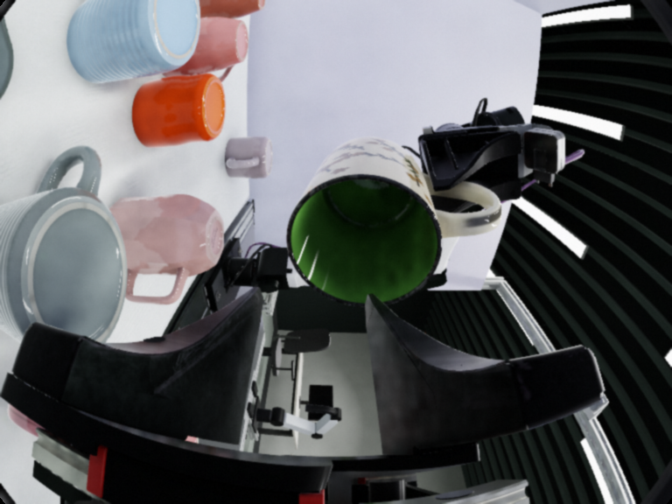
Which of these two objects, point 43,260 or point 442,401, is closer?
point 442,401

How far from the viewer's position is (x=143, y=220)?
21.8 centimetres

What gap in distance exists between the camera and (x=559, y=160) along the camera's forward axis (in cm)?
21.3

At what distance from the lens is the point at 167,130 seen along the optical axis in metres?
0.251

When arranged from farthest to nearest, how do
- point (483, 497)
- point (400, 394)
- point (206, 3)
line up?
point (206, 3) > point (400, 394) > point (483, 497)

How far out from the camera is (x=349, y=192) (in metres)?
0.276

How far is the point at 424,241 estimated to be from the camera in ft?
0.692

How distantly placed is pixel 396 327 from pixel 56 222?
0.164m

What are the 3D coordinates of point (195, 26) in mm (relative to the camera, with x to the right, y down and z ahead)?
(-128, -205, 182)

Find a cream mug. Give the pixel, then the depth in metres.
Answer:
(361, 249), 0.264 metres

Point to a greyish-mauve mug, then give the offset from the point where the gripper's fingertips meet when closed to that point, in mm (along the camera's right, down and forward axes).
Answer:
[253,164], offset (-153, -193, 400)

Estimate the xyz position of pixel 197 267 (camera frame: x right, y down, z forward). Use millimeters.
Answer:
(-131, 14, 248)

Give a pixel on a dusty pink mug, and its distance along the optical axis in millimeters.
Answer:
(197, 239), 232 millimeters

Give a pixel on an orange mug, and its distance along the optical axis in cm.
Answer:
(190,107), 23.8 cm

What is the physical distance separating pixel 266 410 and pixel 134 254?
3.016ft

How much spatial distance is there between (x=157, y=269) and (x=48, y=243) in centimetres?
15.3

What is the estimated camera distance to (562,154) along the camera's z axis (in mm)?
212

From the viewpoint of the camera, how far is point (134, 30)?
0.119 m

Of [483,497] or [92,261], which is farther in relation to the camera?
[92,261]

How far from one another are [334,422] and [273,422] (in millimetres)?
224

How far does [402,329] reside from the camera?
9.4cm
